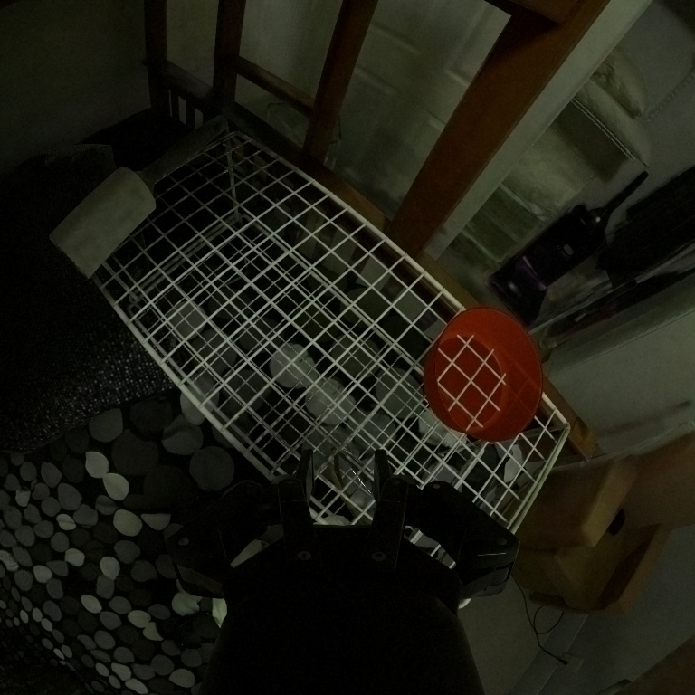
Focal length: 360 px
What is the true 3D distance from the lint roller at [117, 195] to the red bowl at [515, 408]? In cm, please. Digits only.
43.1
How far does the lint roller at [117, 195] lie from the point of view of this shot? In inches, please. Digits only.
10.3
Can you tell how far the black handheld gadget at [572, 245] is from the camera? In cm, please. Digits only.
155.7
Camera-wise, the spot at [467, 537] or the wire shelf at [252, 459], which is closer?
spot at [467, 537]
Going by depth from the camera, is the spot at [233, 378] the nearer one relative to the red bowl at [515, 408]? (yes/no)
No.
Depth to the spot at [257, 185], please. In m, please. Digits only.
1.773
